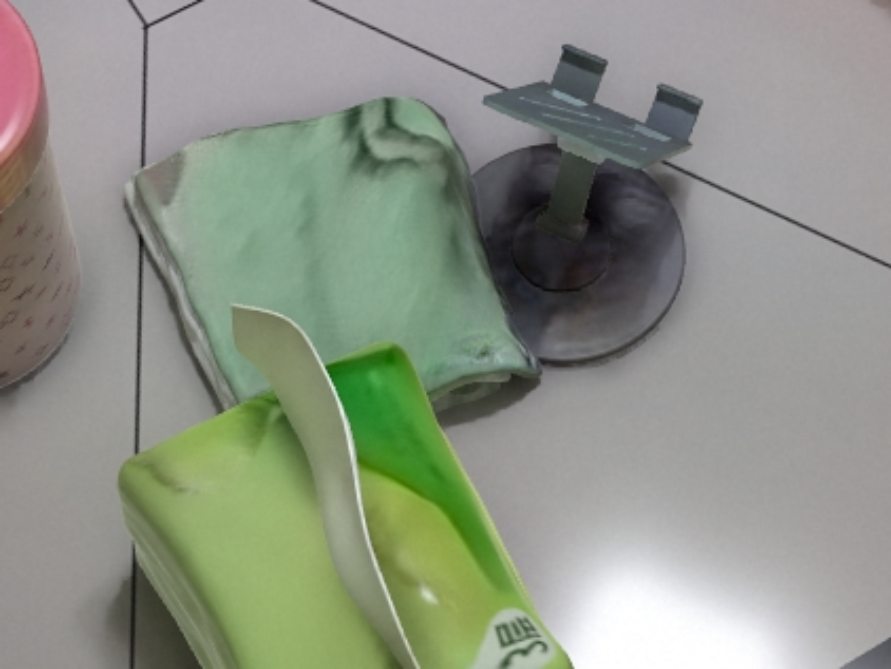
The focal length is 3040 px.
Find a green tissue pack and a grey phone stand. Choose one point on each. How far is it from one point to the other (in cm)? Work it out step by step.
Green tissue pack: at (332, 456), depth ≈ 86.5 cm
Grey phone stand: at (558, 224), depth ≈ 100.5 cm
Offset across the image ≈ 8.6 cm
Depth offset = 100.5 - 86.5 = 14.0 cm
Straight-line distance = √(offset across the image² + depth offset²) = √(8.6² + 14.0²) = 16.4 cm
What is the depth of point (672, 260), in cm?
101.0
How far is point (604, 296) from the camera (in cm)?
100.2
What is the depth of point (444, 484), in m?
0.887
